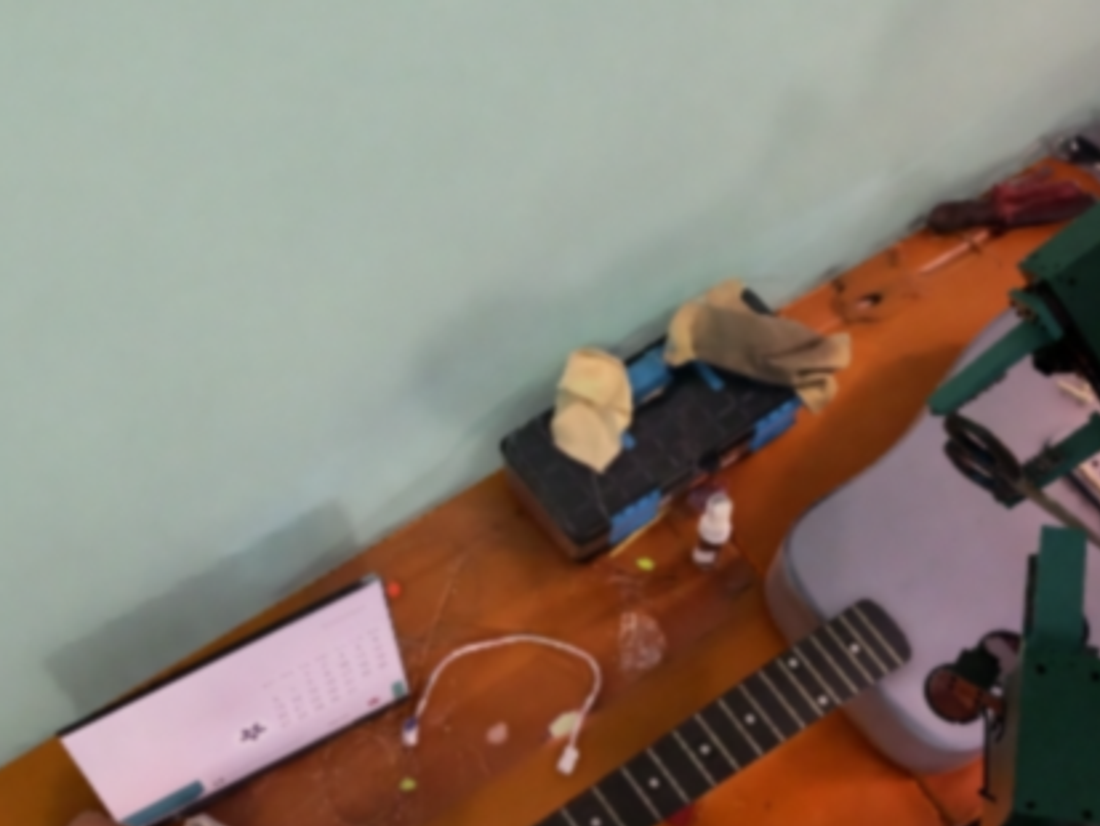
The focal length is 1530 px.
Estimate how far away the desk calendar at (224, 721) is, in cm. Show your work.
Actual size ≈ 25.6 cm
Edge pixels: (93, 787), (396, 636)
Apparent size = √((396 - 93)² + (787 - 636)²) = 339 px
Depth = focal length · actual size / apparent size = 1530 · 25.6 / 339 = 115.5 cm
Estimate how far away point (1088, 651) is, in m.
0.80
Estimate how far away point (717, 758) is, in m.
1.14
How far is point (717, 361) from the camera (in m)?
1.26
